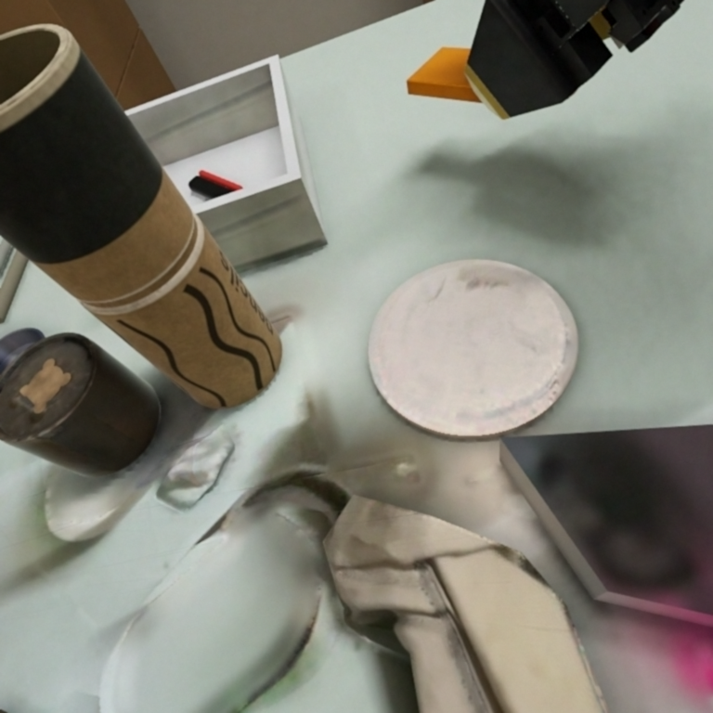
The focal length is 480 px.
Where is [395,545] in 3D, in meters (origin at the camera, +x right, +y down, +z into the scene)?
(0.017, 0.084, 0.213)

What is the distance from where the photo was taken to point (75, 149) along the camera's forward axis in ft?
0.52

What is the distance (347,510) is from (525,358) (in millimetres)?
119

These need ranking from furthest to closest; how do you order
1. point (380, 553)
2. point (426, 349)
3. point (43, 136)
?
1. point (426, 349)
2. point (380, 553)
3. point (43, 136)

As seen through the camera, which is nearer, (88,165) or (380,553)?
(88,165)

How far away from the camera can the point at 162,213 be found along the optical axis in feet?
0.64

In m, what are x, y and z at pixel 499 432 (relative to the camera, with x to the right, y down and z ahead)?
(0.072, 0.038, 0.240)

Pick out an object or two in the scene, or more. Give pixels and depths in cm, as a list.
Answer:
- crumpled clear scrap (197, 477): 26.4 cm
- dark brown cylinder (104, 425): 25.9 cm
- cardboard pencil tube (54, 155): 15.4 cm
- beige cloth (511, 647): 18.0 cm

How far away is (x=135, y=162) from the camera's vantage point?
0.587 ft

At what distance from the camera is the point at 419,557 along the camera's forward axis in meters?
0.21

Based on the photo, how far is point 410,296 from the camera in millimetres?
285

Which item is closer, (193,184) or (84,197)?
(84,197)

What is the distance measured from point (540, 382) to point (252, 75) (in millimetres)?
334

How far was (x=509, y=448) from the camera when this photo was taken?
8.21 inches

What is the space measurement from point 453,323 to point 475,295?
0.02 meters

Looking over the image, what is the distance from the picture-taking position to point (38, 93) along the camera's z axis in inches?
5.65

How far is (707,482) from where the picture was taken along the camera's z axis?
0.18m
